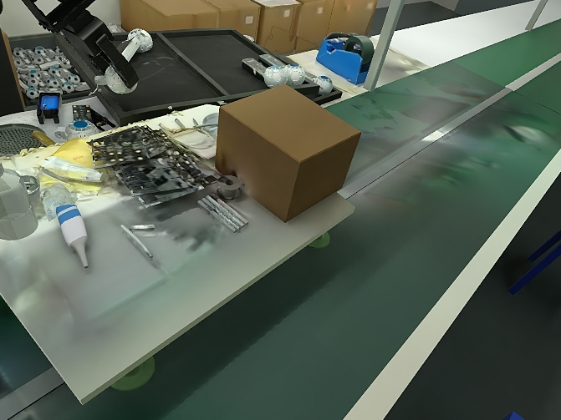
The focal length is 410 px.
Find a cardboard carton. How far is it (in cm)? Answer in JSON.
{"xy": [307, 149], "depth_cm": 69.0}
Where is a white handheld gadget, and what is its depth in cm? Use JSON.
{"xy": [255, 68], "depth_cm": 117.3}
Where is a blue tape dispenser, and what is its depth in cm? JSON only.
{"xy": [344, 67], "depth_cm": 148.3}
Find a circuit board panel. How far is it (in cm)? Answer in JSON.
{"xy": [121, 154], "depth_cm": 73.7}
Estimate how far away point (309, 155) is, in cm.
67.7
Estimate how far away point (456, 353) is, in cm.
163.4
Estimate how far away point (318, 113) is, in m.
0.786
